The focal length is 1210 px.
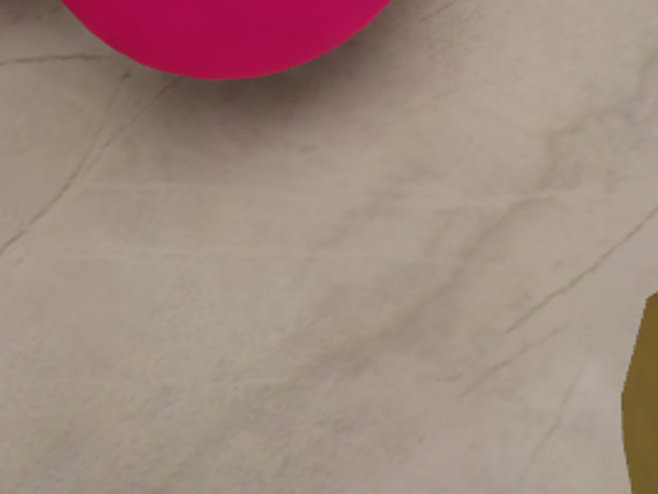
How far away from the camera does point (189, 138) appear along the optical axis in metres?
0.18

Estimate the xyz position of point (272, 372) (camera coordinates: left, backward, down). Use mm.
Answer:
(8, -168, 18)

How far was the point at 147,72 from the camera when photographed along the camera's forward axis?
0.19 m

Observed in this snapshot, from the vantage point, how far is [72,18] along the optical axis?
0.20 metres

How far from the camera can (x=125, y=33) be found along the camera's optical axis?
5.97 inches

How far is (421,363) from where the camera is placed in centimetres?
16.6

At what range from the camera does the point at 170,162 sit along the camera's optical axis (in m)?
0.18

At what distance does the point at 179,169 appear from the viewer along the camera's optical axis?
0.600 ft

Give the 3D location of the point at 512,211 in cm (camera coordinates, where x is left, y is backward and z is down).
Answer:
(-2.6, -17.4, -0.5)

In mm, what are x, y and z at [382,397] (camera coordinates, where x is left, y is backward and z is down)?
(-7, -164, 20)

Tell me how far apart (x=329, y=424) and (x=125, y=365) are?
0.100 ft

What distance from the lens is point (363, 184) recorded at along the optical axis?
17.8cm

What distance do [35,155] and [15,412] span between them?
41 millimetres

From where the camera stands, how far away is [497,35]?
0.610 ft
